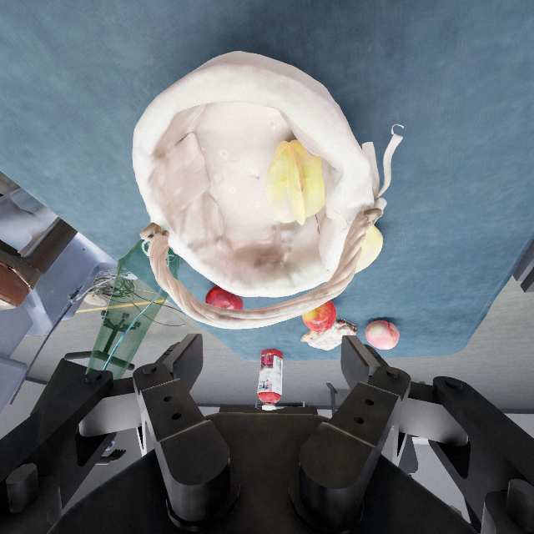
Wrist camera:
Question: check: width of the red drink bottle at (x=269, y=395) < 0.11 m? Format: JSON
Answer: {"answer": true}

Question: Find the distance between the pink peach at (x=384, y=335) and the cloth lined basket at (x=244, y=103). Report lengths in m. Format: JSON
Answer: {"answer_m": 0.543}

